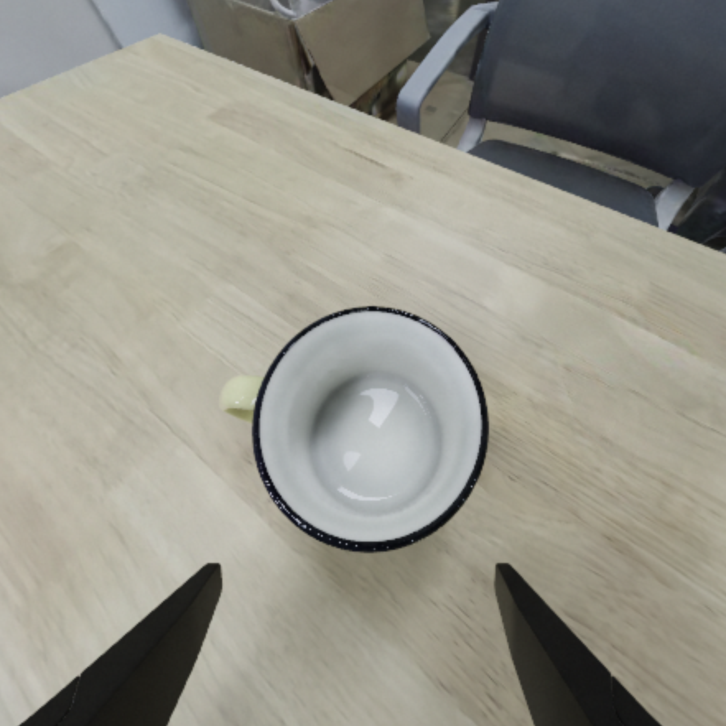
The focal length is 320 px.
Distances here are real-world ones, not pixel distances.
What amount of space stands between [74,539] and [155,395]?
82 millimetres

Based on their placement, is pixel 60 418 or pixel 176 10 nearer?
pixel 60 418

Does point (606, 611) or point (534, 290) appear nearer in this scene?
point (606, 611)

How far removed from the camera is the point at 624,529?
0.19m

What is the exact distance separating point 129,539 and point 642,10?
898 millimetres

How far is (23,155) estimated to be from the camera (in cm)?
34.0

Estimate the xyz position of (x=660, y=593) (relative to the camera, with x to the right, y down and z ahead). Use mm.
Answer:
(158, 113, 182)

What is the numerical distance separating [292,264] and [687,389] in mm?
310

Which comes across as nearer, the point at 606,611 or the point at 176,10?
the point at 606,611

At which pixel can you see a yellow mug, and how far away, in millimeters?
(366, 418), 210 millimeters

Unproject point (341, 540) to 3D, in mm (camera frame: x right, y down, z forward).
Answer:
(-6, 55, 122)

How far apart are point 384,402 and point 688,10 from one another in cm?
76.0

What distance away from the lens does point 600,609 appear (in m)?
0.18

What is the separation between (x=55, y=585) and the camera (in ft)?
0.68

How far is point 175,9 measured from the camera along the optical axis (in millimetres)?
1048

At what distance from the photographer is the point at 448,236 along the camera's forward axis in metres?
0.27

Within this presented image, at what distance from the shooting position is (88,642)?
198 mm

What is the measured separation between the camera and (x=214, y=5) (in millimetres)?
935
